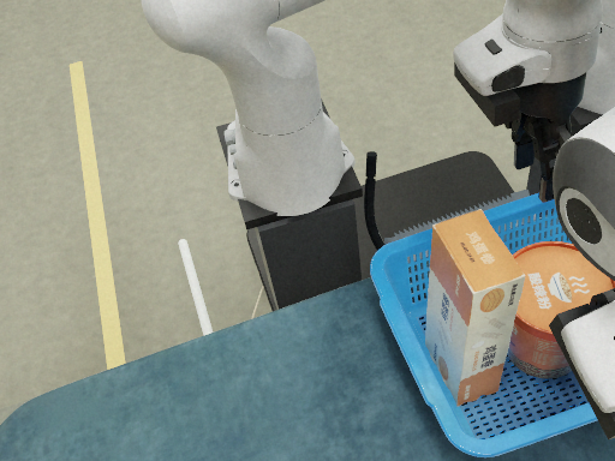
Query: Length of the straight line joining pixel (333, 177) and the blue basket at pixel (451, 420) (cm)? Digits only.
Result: 41.9
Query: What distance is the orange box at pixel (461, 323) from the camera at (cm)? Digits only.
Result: 72.8
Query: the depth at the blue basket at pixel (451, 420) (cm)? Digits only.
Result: 73.0
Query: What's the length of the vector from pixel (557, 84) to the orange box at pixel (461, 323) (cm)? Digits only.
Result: 24.4
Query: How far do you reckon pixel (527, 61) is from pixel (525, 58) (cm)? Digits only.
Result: 0.4
